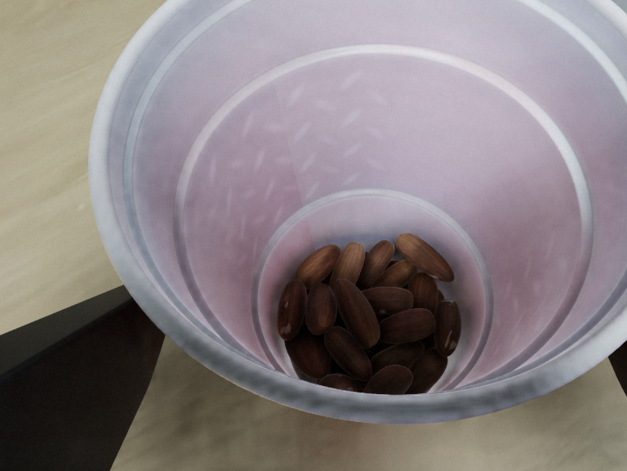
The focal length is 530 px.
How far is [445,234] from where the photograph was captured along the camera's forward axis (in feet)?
0.559

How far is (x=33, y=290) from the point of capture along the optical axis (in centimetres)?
21.1

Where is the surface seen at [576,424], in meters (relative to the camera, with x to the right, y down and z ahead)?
(0.089, 0.064, 0.175)

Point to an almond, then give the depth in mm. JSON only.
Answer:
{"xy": [345, 294], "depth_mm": 169}

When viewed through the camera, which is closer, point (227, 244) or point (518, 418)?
point (227, 244)

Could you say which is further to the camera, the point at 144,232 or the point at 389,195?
the point at 389,195

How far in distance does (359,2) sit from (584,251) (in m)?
0.071

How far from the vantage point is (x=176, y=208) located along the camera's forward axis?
0.109 m

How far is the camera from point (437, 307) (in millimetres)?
174

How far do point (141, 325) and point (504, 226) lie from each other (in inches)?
3.78

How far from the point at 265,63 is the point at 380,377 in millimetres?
93

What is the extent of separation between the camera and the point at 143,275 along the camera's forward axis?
0.242ft

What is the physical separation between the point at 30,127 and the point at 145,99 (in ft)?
0.602

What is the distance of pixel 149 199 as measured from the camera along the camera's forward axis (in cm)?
9.7

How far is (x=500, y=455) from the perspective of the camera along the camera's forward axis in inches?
6.80

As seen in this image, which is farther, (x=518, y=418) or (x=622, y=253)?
(x=518, y=418)

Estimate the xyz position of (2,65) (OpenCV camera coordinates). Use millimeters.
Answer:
(-153, -84, 269)

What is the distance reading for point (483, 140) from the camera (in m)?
0.134
